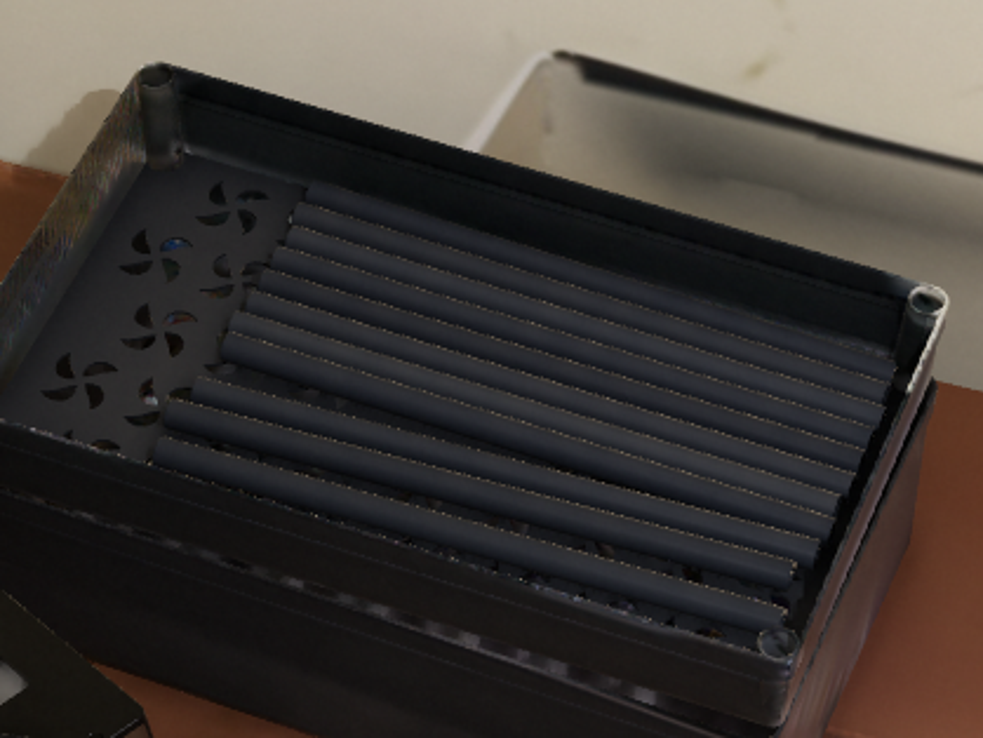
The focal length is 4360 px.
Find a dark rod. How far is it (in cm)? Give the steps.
Location: (525, 435)
Endpoints: (221, 345), (834, 534)
Span in the image = √((834 - 221)² + (534 - 345)²) = 641 px
True span ≈ 25.8 cm
Depth = focal length · true span / span in the image = 4360 · 25.8 / 641 = 175.5 cm
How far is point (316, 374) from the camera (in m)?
1.726
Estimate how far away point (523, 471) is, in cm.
169.6
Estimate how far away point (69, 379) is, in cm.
173.4
